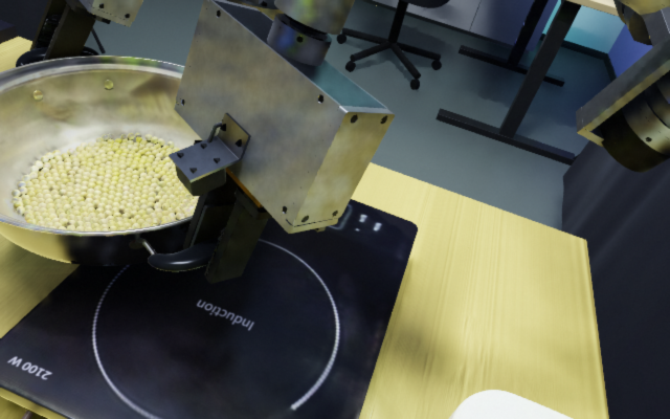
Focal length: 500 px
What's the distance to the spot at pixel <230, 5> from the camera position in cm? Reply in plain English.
Seen from the camera, the spot at pixel <230, 5> lies at a depth of 32.4 cm.
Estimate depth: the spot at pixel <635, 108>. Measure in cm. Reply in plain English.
The scene depth at the spot at pixel <635, 108> is 37.3 cm.
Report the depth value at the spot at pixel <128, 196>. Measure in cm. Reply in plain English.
The picture puts the spot at pixel <128, 196> at a depth of 49.5 cm.
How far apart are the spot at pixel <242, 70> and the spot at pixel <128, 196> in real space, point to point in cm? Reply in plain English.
Measured in 3D, the distance from the spot at pixel <242, 70> to the spot at pixel <128, 196> is 25.6 cm.
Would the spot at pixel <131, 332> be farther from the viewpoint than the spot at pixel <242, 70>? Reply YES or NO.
YES
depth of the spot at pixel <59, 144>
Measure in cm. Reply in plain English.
Measured from the camera, the spot at pixel <59, 144> is 53.0 cm away.
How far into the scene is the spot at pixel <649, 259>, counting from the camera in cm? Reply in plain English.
Along the camera's viewing axis, the spot at pixel <649, 259> is 110.2 cm out.
